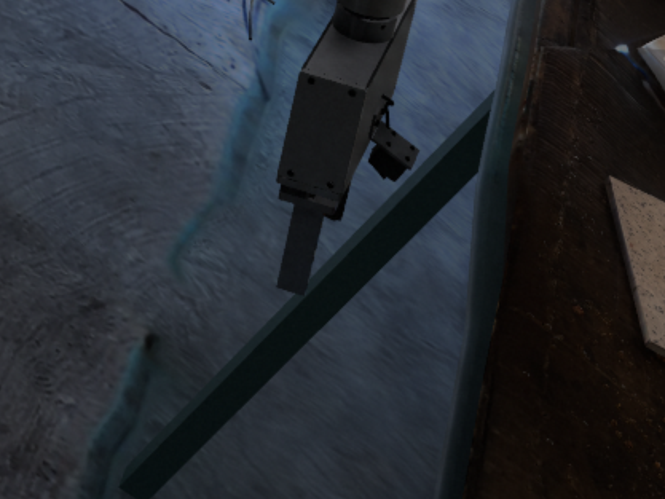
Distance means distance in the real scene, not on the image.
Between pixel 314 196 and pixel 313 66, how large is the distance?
93mm

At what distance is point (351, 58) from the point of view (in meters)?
1.274

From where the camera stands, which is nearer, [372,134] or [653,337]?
[372,134]

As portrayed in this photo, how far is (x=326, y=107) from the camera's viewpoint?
1254 millimetres

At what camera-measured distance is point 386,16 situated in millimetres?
1285

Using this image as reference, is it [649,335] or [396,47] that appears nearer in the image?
[396,47]

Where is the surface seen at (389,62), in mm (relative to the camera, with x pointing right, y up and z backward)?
(38, 123, -1329)

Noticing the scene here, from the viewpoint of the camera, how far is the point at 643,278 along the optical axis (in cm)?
176.0

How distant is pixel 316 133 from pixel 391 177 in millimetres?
101

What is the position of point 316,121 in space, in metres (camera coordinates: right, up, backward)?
(-0.010, 0.080, -1.260)

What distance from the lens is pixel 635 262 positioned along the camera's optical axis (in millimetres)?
1769

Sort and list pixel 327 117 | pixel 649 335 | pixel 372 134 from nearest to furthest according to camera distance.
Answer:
pixel 327 117 < pixel 372 134 < pixel 649 335

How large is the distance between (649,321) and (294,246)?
482 millimetres

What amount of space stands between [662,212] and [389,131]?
57.8 centimetres

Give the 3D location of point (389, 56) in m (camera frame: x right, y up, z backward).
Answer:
(0.038, 0.126, -1.316)

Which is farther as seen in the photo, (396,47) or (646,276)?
(646,276)

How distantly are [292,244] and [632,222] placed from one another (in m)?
0.559

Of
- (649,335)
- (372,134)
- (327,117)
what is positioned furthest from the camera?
(649,335)

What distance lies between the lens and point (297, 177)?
4.213ft

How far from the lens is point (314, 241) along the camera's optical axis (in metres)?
1.335

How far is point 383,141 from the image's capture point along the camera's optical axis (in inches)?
52.83

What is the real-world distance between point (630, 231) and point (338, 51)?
0.595 m

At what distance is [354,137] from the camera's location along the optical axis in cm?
126.0
